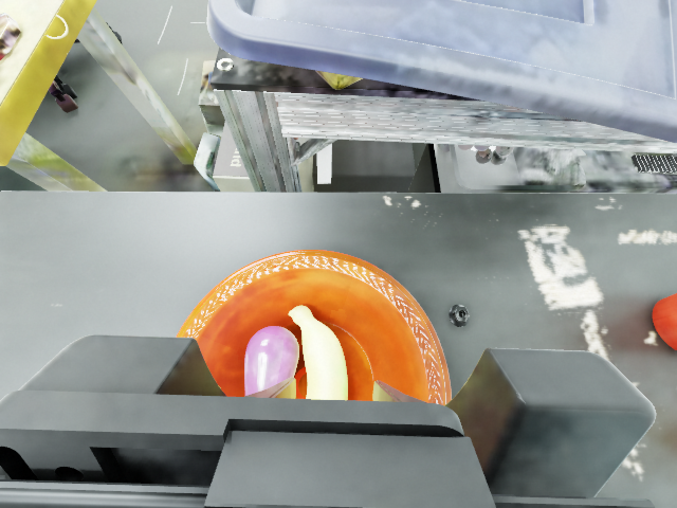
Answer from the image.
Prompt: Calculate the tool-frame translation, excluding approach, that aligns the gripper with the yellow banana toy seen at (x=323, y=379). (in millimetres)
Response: Left: 9 millimeters / down: 39 millimeters.

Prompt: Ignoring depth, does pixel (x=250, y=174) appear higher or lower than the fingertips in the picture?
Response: Higher.

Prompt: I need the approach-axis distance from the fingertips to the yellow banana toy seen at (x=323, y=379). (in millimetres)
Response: ~37 millimeters.

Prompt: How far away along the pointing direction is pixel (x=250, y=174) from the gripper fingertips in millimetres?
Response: ~250 millimeters.

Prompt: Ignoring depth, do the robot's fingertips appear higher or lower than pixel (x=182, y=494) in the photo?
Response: Higher.

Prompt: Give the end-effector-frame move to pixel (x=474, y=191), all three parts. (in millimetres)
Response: Right: 164 millimeters / up: 24 millimeters / forward: 263 millimeters.

